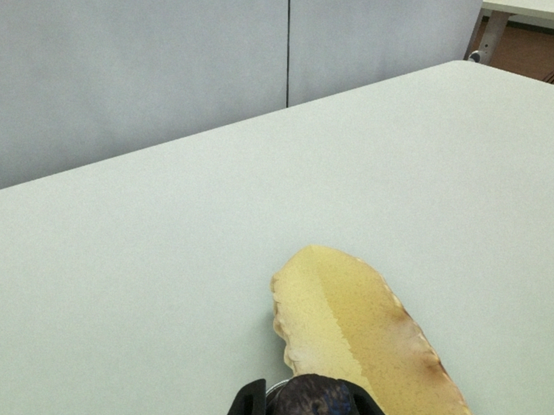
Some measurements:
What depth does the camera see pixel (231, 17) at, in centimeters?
around 34.9 centimeters
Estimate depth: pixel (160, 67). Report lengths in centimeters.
around 33.8 centimeters
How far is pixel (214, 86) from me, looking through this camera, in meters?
around 0.381 meters
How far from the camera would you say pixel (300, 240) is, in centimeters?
around 26.5 centimeters
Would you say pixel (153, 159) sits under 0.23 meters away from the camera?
nope
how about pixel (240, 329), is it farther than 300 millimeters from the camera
nope
